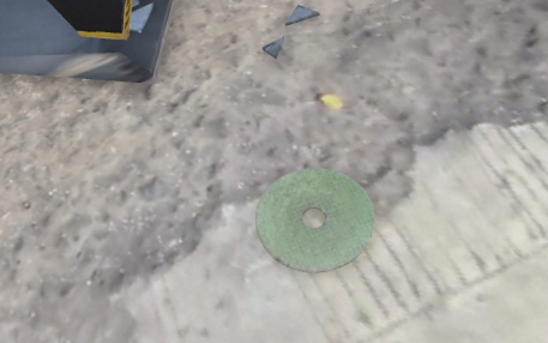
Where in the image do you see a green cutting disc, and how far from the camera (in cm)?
(345,197), 46.3 cm

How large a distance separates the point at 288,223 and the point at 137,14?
0.22 m

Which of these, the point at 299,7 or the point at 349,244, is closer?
the point at 349,244

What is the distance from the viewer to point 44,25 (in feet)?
1.81

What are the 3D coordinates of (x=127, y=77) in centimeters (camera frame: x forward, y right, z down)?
(52.8, -11.5, -7.4)

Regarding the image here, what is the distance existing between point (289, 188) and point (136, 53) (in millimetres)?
170

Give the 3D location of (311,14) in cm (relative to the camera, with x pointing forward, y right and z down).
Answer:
(55.6, 3.0, -12.7)

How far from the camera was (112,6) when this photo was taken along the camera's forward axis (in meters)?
0.47

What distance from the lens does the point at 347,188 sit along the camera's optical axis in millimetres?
467

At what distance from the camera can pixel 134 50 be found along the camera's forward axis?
53.1cm

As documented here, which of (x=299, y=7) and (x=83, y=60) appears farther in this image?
(x=299, y=7)

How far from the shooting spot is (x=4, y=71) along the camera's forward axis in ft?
1.79

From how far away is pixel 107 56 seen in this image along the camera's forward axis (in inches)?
19.97

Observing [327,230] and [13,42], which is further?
[13,42]

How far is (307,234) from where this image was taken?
0.45 m

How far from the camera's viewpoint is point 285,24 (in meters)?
0.55

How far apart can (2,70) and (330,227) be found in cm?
30.0
